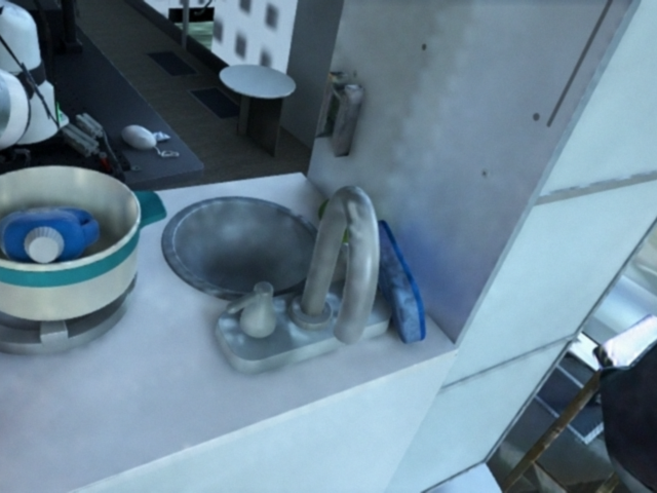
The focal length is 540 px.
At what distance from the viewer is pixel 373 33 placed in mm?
514

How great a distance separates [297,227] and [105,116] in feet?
2.92

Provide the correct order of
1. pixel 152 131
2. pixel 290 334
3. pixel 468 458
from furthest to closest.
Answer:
1. pixel 152 131
2. pixel 468 458
3. pixel 290 334

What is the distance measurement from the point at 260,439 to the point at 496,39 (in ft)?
1.12

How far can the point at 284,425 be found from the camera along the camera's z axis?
16.34 inches

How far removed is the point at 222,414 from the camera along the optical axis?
1.274 feet

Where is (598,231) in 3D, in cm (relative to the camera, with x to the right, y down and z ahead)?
(25.2, -1.4, 51.8)

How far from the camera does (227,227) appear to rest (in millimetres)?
604

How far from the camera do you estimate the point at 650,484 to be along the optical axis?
1406 millimetres

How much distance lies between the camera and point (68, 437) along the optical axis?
351 mm

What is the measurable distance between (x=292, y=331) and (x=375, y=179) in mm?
191

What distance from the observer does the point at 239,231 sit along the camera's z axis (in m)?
0.61

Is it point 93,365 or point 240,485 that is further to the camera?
point 240,485

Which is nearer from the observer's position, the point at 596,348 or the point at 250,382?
the point at 250,382

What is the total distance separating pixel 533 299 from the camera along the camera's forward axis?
1.777ft

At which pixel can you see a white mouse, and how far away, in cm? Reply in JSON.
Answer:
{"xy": [141, 142], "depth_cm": 118.0}

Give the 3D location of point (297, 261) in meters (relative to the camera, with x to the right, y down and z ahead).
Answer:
(-0.034, 0.016, 0.591)

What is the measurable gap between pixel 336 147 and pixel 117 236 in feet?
0.78
